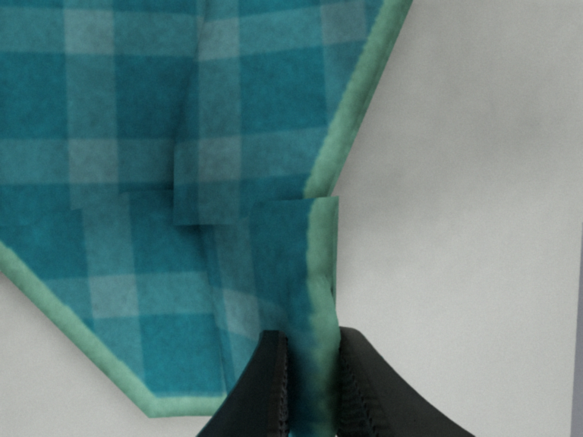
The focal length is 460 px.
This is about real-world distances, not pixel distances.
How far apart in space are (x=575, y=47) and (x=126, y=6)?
0.181 meters

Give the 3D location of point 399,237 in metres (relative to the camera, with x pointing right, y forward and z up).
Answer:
(0.044, 0.188, -0.008)

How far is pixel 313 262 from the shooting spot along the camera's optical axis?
4.62 inches

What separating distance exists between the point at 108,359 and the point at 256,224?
0.228 ft

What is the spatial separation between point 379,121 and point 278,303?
92mm

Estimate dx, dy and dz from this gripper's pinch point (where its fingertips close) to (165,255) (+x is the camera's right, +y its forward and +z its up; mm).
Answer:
(-45, 26, 24)

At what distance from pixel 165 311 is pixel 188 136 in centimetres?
5.6

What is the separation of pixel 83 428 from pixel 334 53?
0.155 m

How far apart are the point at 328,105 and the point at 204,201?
1.84 inches

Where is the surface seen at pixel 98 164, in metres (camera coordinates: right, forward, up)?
(-0.060, 0.144, 0.017)

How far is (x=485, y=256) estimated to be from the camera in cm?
19.9

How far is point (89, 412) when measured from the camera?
0.166m

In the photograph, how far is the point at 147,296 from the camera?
0.148 meters

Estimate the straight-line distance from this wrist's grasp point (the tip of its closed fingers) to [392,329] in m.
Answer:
0.081

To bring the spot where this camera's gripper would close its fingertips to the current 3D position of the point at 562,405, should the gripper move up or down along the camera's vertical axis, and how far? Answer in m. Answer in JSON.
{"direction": "down", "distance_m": 0.052}

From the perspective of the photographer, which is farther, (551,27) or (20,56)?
(551,27)

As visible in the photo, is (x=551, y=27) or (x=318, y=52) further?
(x=551, y=27)

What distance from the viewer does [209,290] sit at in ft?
0.484

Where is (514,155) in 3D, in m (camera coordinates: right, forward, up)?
(0.094, 0.197, 0.027)

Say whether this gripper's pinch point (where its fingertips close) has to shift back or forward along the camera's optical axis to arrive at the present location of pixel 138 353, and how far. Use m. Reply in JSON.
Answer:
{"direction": "forward", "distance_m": 0.030}

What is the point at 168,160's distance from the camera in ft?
0.484

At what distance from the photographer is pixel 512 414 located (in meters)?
0.212

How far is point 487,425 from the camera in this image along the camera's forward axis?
0.209 m

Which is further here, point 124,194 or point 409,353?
point 409,353

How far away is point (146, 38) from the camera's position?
0.147 metres
